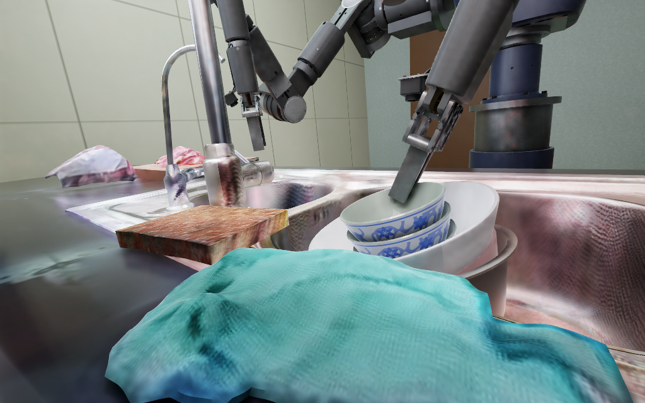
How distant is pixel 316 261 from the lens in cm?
15.9

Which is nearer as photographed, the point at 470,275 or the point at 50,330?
the point at 50,330

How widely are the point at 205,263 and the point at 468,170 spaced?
1.580ft

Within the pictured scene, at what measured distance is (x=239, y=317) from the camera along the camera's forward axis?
0.434ft

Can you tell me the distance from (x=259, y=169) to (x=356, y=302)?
0.897ft

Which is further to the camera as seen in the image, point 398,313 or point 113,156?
point 113,156

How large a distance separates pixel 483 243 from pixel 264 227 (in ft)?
0.618

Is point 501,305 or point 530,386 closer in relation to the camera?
point 530,386

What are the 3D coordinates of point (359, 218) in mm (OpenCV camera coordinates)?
(45, 20, 344)

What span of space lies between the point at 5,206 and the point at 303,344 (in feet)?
2.564

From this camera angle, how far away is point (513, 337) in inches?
4.37

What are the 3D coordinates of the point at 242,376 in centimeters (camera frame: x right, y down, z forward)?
(-3.1, 6.8, 11.0)

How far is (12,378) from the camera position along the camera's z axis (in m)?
0.127

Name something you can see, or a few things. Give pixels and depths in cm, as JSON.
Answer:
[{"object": "small steel filter tap", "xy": [174, 174], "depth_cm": 40.4}, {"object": "steel faucet spout", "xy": [203, 31], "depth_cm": 30.3}, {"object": "metallic faucet valve", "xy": [265, 165], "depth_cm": 38.1}]

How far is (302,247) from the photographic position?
0.397 m

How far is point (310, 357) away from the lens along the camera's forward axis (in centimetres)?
11.3

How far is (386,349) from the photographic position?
11.1cm

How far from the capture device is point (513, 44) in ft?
2.096
